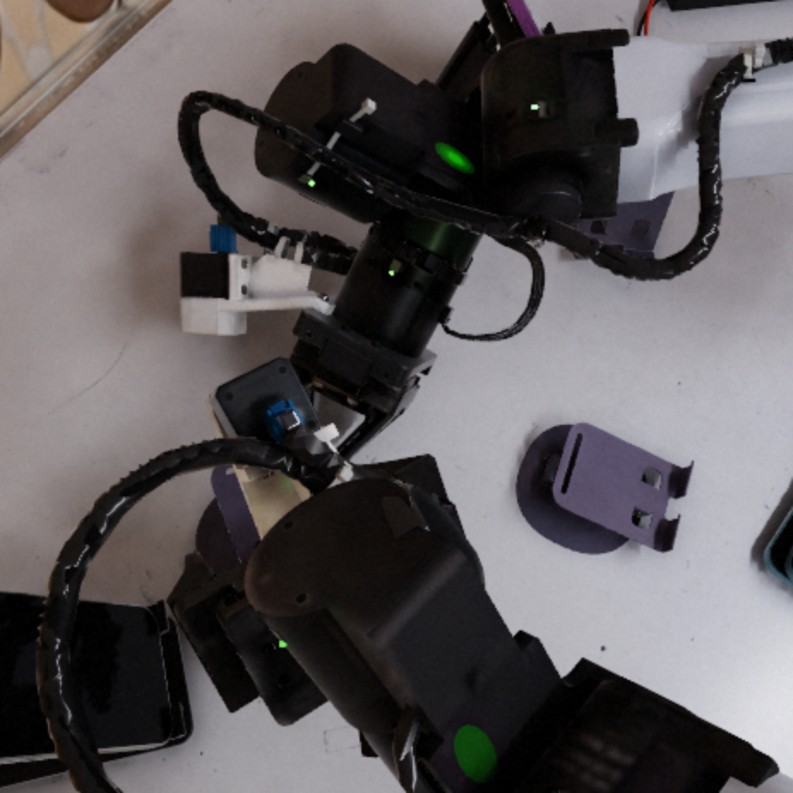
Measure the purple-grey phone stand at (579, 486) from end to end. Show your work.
Actual size ~ 10.4 cm
Opposite edges: (520, 465), (679, 523)
Size in pixels = sqrt((679 - 520)**2 + (523 - 465)**2) = 169 px
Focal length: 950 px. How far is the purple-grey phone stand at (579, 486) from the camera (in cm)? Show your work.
Distance = focal length * actual size / size in pixels = 950 * 10.4 / 169 = 58.5 cm
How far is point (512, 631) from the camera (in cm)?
56.6
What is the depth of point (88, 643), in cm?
43.8
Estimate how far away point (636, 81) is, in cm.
43.7
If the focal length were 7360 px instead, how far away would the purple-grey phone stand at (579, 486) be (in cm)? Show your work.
Distance = focal length * actual size / size in pixels = 7360 * 10.4 / 169 = 452.9 cm
